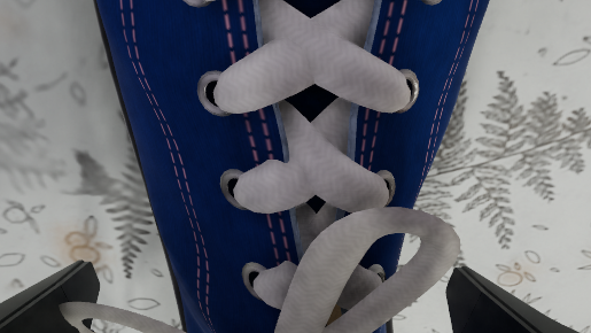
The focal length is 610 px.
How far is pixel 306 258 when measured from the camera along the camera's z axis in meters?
0.095

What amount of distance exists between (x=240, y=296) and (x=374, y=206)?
35mm

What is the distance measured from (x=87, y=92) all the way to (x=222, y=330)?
0.250ft

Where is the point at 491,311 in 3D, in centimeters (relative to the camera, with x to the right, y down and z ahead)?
(3.9, 2.9, 12.1)

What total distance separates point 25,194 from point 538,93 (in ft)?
0.494

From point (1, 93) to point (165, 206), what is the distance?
0.215ft

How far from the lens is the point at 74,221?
0.187 meters

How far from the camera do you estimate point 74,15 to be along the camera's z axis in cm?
15.3

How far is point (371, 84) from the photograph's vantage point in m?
0.101

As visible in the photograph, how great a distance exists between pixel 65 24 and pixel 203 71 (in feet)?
0.221

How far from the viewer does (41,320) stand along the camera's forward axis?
0.117 m

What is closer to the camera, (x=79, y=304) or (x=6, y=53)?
(x=79, y=304)

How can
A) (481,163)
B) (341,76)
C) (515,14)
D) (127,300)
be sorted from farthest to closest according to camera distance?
(127,300) > (481,163) > (515,14) > (341,76)

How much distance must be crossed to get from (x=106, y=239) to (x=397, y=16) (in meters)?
0.127

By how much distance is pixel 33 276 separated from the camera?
198 millimetres

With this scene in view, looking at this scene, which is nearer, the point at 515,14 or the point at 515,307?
the point at 515,307

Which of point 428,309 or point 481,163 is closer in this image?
point 481,163

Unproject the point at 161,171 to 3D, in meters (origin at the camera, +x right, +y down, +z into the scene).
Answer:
(-0.028, 0.001, 0.128)

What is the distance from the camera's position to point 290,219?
10.8 centimetres

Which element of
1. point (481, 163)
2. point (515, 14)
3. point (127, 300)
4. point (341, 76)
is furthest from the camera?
point (127, 300)

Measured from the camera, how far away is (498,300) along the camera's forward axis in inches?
4.74

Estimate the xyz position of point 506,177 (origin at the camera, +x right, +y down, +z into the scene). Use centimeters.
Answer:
(6.3, 0.3, 18.1)

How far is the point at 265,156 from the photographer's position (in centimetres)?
10.6
